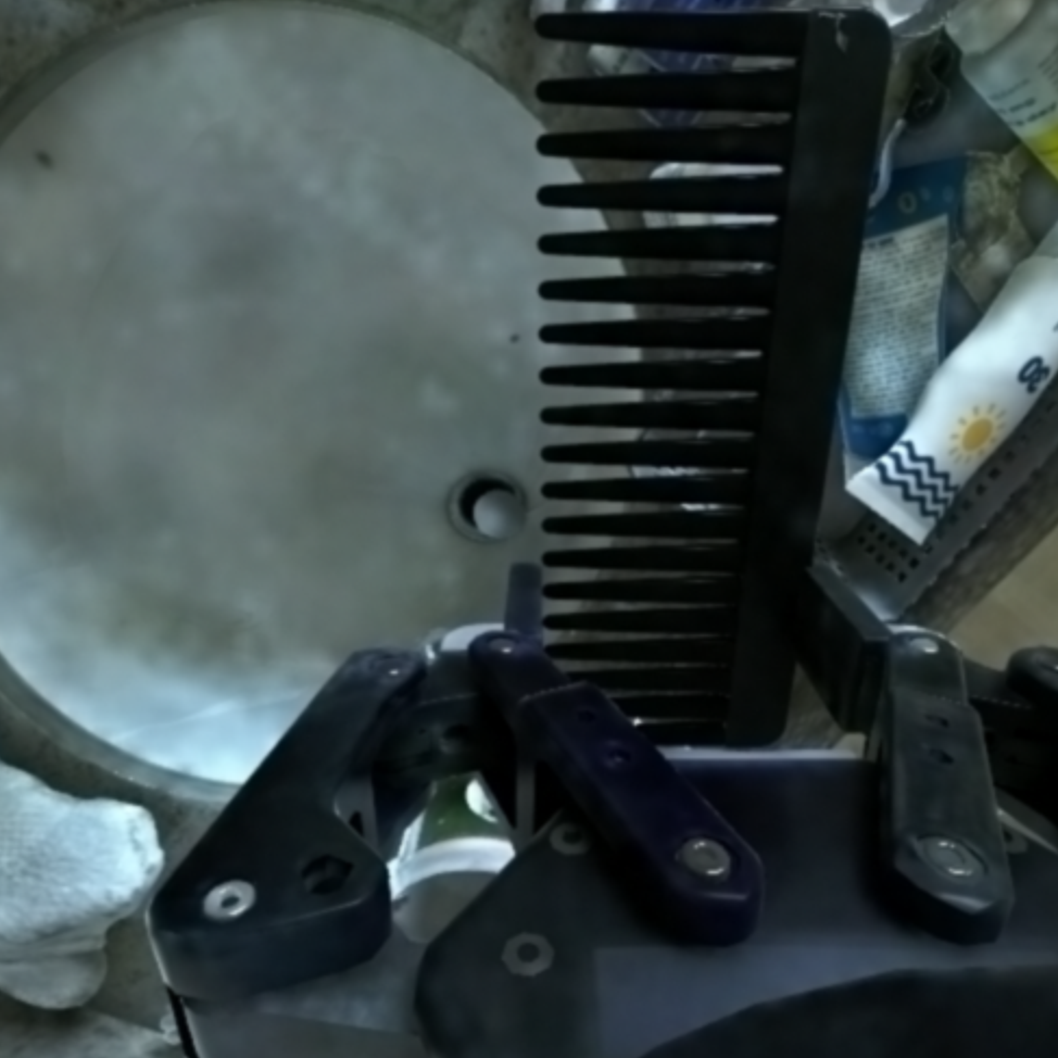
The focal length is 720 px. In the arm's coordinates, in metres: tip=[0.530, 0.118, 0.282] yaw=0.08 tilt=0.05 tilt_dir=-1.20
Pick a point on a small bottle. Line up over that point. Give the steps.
Small bottle: at (1017, 16)
Spot straight below the gripper: (584, 358)
Gap right in the image ≈ 0.130 m
Gap up in the image ≈ 0.144 m
Image right, in the arm's axes = (cos(yaw), sin(yaw)) = (cos(0.08), sin(0.08)) = (0.997, 0.080)
Image up, in the arm's axes = (-sin(yaw), cos(yaw)) = (-0.080, 0.997)
Move = gap right × image right + gap up × image up = 0.130 × (0.997, 0.080) + 0.144 × (-0.080, 0.997) = (0.118, 0.154) m
New position = tip + move = (0.530, 0.118) + (0.118, 0.154) = (0.648, 0.272) m
Length of the move = √(0.118² + 0.154²) = 0.194 m
Already lined up (within 0.02 m)? 0.194 ≥ 0.02, so no
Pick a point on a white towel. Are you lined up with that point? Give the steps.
White towel: at (7, 887)
Spot straight below the gripper: (584, 358)
Gap right in the image ≈ -0.319 m
Gap up in the image ≈ -0.253 m
Image right, in the arm's axes = (cos(yaw), sin(yaw)) = (cos(0.08), sin(0.08)) = (0.997, 0.080)
Image up, in the arm's axes = (-sin(yaw), cos(yaw)) = (-0.080, 0.997)
Move = gap right × image right + gap up × image up = -0.319 × (0.997, 0.080) + (-0.253) × (-0.080, 0.997) = (-0.298, -0.278) m
New position = tip + move = (0.530, 0.118) + (-0.298, -0.278) = (0.232, -0.160) m
Length of the move = √((-0.298)² + (-0.278)²) = 0.408 m
Lined up (within 0.02 m)? 0.408 ≥ 0.02, so no
